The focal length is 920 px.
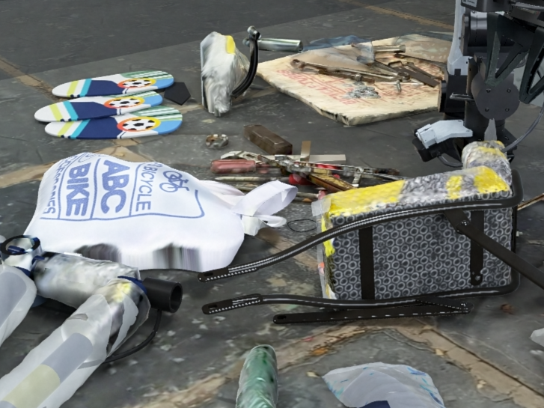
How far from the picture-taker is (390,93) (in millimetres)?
1899

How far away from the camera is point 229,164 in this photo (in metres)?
1.545

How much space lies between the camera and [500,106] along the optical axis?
1.227 meters

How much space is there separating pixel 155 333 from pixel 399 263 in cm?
30.8

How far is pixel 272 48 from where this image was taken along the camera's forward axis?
72.26 inches

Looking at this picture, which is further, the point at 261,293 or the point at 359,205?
the point at 261,293

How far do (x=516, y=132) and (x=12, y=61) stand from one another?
1245mm

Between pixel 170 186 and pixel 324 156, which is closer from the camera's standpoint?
pixel 170 186

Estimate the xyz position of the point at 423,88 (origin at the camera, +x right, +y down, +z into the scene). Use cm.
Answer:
(31.4, -24.0, 192.1)

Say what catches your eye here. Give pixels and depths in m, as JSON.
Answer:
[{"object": "printed oval panel", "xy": [123, 105], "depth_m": 1.865}, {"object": "white bag", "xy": [85, 207], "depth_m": 1.264}]

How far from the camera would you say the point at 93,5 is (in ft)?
9.211

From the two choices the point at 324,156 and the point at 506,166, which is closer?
the point at 506,166

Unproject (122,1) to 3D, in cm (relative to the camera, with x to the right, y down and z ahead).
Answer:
(-46.7, -63.1, 284.1)

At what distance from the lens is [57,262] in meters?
1.124

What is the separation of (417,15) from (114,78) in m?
0.923

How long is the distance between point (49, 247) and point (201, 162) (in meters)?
0.434

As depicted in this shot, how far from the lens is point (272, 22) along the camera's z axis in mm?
2521

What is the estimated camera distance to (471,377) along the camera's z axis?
1013 millimetres
